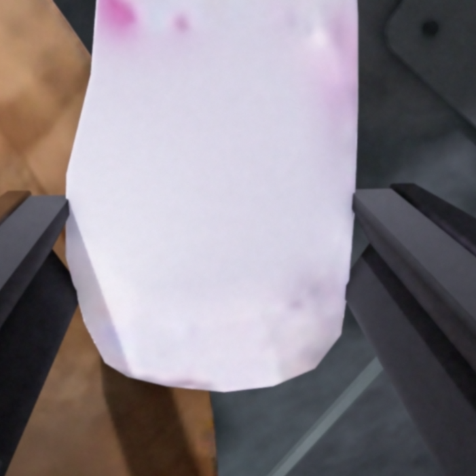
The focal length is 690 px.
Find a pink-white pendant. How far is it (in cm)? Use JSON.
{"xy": [207, 135], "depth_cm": 11.8}
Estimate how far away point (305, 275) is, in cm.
12.8
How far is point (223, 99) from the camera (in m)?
0.12
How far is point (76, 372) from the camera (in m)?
0.17
